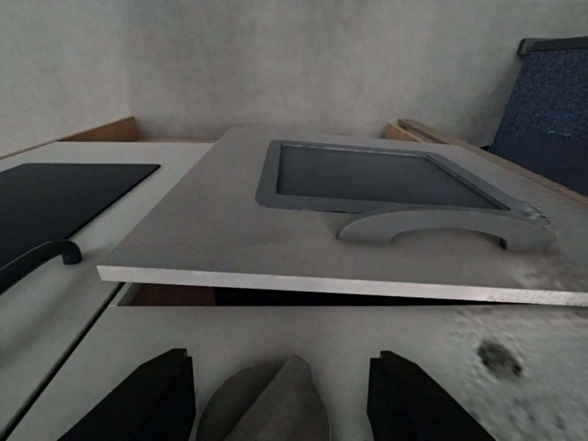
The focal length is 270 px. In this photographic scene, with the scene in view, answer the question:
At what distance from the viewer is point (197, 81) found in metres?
0.582

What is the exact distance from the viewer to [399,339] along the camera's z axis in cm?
11.9

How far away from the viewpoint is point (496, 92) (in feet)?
1.971

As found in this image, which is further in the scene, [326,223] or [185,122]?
[185,122]

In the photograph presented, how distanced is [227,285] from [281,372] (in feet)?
0.170

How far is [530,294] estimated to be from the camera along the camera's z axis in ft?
0.422

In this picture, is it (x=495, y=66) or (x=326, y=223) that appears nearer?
(x=326, y=223)

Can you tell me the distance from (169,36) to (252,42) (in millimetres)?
170

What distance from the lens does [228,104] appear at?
0.607 metres

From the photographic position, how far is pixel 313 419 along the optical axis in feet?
0.263

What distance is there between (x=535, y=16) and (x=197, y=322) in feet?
2.649

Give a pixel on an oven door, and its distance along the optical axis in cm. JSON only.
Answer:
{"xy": [234, 200], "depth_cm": 18.3}

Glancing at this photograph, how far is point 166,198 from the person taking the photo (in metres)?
0.176

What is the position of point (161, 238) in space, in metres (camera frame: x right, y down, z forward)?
(-0.069, 0.009, 0.138)

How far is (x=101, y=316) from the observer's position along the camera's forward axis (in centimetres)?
12.8

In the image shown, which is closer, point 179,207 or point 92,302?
point 92,302

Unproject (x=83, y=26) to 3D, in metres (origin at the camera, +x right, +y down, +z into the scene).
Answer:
(-0.420, -0.388, 0.531)

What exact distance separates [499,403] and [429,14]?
671mm
